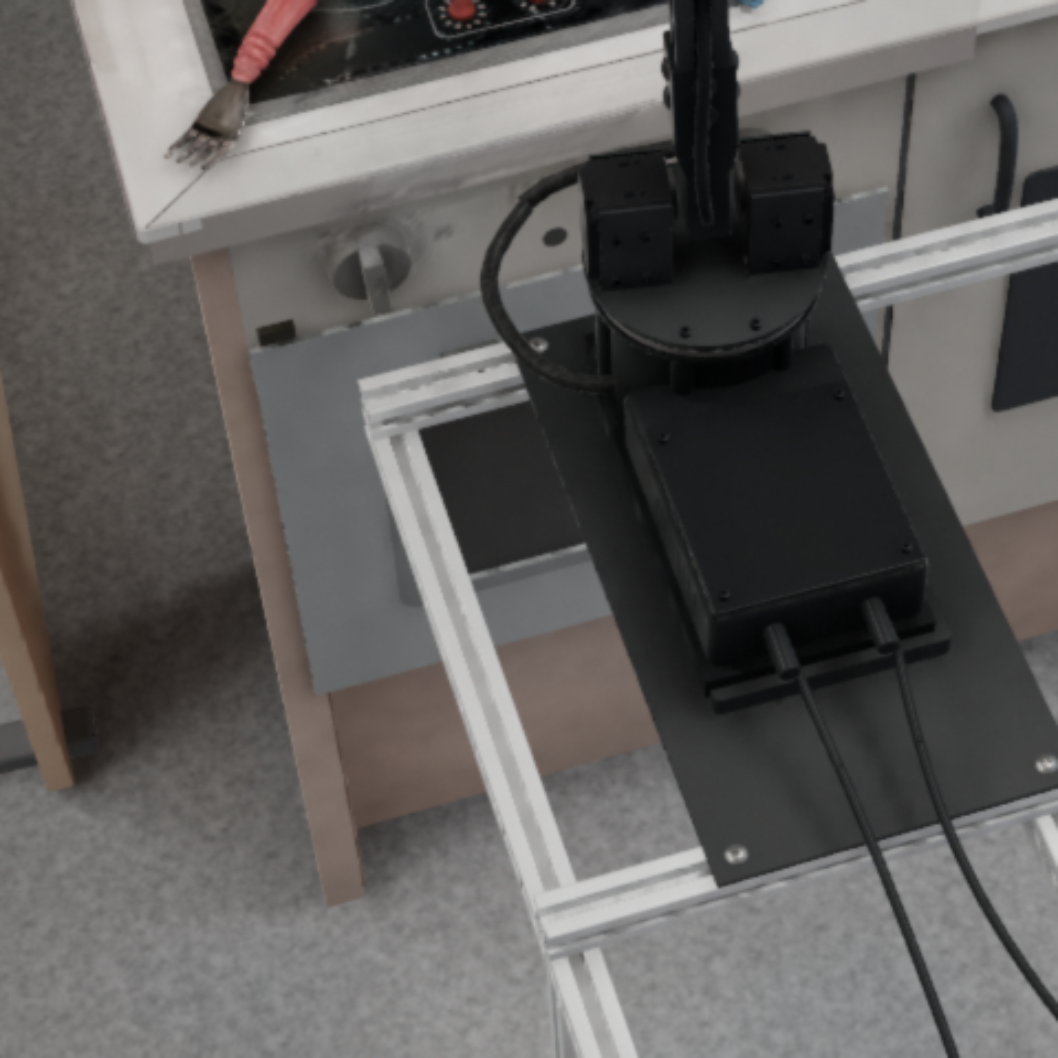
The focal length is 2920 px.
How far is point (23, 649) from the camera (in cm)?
177.7
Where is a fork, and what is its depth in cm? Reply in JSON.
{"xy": [283, 14], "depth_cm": 134.7}
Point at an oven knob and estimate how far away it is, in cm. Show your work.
Pixel: (349, 261)
Opposite edges: (330, 243), (403, 279)
Span in the image = √((403 - 330)² + (279 - 243)²) = 81 px
True span ≈ 4.0 cm
Depth = focal length × true span / span in the image = 2920 × 4.0 / 81 = 144.2 cm
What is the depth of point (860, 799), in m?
1.13
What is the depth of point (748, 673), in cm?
114.5
